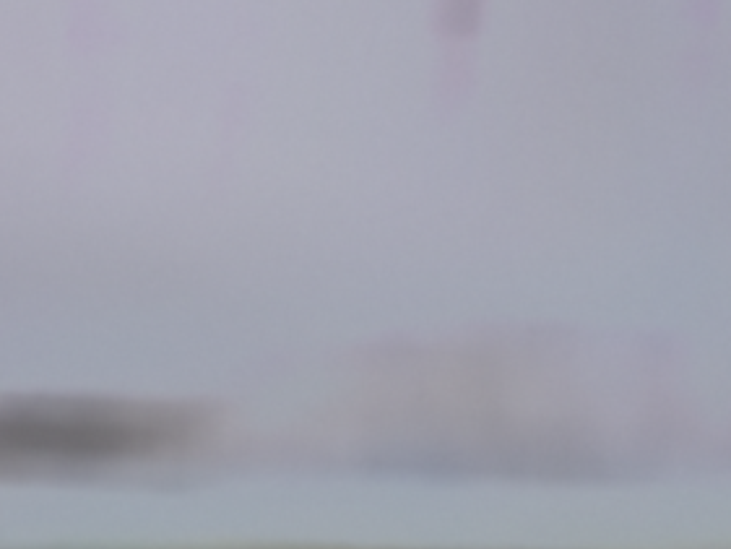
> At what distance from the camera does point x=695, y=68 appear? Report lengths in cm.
7.5
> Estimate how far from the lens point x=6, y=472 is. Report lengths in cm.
7.2
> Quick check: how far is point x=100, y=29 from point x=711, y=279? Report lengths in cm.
2.9
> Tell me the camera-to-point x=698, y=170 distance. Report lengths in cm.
7.4
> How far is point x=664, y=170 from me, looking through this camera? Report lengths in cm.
7.4
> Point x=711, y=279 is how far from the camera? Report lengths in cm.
7.3
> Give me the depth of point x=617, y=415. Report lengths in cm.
7.2
